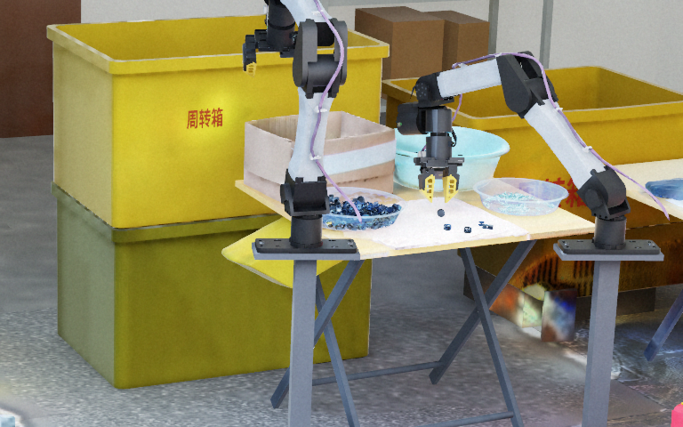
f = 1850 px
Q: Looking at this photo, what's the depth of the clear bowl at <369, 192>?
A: Its depth is about 4.05 m.
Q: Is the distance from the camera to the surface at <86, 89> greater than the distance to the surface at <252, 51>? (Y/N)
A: Y.
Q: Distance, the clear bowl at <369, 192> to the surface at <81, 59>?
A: Looks like 0.83 m.
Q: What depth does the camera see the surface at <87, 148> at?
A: 4.42 m from the camera.
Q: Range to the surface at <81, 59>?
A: About 4.40 m from the camera.
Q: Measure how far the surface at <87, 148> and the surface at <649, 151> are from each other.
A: 1.44 m
